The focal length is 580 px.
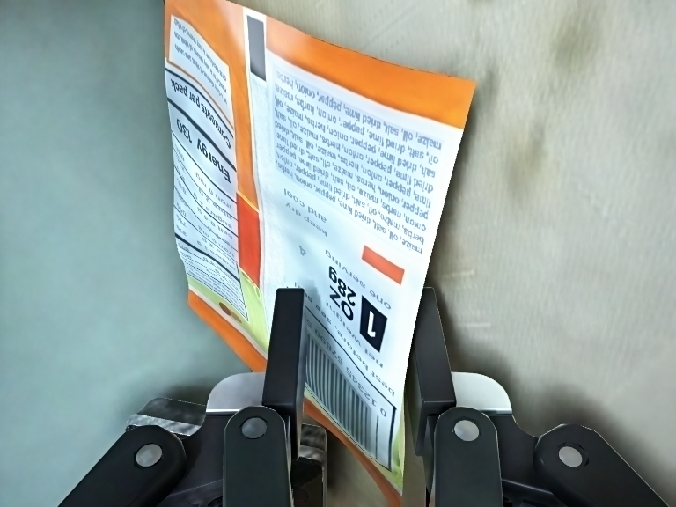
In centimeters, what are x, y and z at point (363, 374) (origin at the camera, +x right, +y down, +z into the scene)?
(0.6, 3.0, 14.5)

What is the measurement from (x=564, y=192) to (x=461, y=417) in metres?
0.05

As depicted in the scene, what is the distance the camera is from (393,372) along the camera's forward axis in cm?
13.6

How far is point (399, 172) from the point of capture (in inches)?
4.52

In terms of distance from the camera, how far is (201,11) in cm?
15.0

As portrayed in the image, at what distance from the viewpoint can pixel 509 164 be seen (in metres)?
0.12

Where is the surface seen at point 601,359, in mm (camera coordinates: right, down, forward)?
(54, 22, 119)

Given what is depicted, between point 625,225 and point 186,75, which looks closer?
point 625,225

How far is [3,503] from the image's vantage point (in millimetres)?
252

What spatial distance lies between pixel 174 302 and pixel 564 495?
20.2 cm

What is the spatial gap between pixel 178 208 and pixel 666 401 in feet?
0.52

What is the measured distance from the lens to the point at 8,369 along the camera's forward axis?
0.23m

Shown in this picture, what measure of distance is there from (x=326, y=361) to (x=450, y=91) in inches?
3.32

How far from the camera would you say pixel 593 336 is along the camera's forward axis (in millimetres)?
119

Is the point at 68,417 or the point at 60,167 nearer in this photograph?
the point at 60,167

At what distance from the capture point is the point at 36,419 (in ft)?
0.81

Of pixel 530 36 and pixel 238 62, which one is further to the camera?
pixel 238 62
